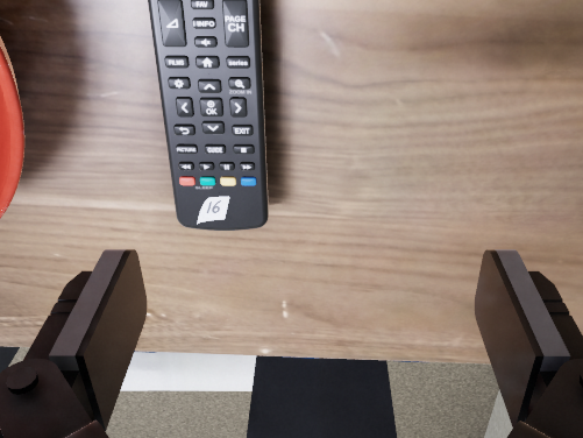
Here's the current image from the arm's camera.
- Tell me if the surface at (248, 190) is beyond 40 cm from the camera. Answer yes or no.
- No.
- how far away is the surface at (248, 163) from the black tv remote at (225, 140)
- 1.5 cm.
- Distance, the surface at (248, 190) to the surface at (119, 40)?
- 8.7 cm.
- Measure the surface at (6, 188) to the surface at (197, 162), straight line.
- 7.8 cm.
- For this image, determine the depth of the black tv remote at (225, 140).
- 25.8 cm.
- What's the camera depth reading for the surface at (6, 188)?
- 23.5 cm.
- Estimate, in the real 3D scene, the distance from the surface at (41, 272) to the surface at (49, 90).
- 11.0 cm.
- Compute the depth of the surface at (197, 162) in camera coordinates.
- 26.4 cm.
